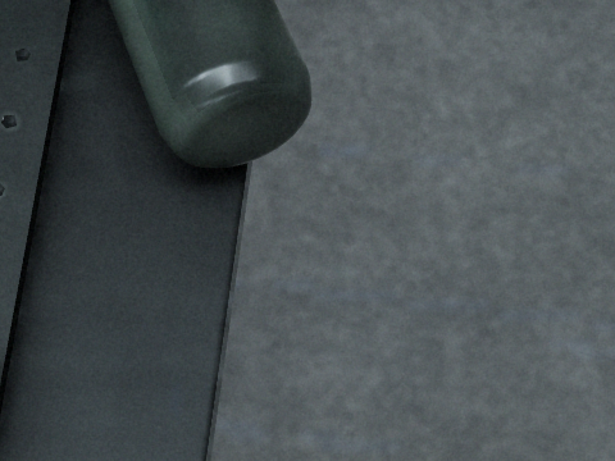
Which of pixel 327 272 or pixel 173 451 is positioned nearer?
pixel 173 451

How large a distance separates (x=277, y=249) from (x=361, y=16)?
0.624ft

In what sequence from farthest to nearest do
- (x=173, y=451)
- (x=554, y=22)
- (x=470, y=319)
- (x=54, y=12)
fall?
(x=554, y=22) → (x=470, y=319) → (x=54, y=12) → (x=173, y=451)

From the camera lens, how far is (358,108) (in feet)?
5.51

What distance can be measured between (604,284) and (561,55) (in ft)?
0.58

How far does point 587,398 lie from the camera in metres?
1.58

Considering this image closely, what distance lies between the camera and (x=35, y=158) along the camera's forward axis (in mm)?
799

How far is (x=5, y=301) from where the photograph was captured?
77.5 cm

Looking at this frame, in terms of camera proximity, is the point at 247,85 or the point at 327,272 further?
the point at 327,272

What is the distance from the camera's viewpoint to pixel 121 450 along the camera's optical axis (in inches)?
30.19

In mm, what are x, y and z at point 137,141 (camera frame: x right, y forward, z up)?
(-56, 817, 29)

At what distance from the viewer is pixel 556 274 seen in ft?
5.33

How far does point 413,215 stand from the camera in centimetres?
164.2

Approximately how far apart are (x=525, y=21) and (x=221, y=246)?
943 millimetres

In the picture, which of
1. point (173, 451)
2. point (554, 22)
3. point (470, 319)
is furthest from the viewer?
point (554, 22)

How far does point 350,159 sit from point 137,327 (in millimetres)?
882

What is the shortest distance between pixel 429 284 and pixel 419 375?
66 mm

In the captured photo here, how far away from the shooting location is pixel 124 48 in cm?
83.3

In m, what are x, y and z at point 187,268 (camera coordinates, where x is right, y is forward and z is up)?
(-0.039, 0.796, -0.012)

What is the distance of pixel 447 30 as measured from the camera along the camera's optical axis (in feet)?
5.61

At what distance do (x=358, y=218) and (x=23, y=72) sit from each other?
83.8cm

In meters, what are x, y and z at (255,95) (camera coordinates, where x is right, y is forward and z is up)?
(-0.016, 0.772, 0.042)
